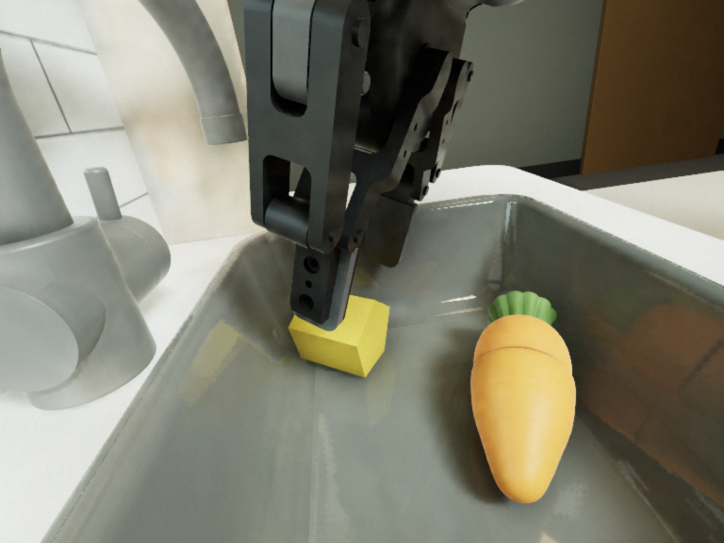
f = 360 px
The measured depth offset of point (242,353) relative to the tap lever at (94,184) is 23 millimeters.
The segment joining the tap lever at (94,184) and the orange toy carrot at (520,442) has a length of 167 millimeters.
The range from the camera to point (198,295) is 161 millimeters.
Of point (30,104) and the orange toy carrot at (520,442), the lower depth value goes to the orange toy carrot at (520,442).
